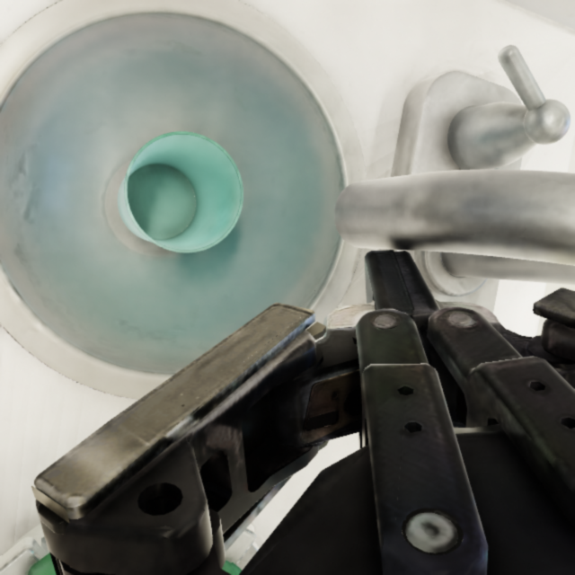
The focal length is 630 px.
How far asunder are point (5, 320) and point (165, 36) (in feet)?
0.432

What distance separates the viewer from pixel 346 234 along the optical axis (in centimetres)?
17.7

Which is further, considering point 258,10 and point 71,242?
point 71,242

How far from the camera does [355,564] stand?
7.6 centimetres

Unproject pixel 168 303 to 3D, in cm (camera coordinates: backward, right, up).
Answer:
(-30.4, -5.7, -0.8)

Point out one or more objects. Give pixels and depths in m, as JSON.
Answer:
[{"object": "faucet spout", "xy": [473, 236], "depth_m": 0.138}, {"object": "faucet handle", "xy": [507, 128], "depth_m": 0.250}, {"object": "teal cup", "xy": [190, 179], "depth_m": 0.310}]

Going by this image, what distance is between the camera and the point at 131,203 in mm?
304

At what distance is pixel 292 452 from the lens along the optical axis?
0.410 ft

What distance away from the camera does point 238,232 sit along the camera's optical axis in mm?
319

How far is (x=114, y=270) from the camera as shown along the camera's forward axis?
30.1 cm

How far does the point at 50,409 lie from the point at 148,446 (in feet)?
0.561

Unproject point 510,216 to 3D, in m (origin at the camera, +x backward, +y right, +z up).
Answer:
(-0.131, 0.046, 0.015)

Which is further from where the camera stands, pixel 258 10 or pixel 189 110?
pixel 189 110

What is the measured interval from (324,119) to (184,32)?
2.67 inches

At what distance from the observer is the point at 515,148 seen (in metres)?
0.253

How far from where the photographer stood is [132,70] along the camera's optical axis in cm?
27.8

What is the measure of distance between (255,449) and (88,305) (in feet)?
0.579

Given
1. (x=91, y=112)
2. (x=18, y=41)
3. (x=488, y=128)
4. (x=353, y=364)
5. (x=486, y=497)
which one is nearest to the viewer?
(x=486, y=497)
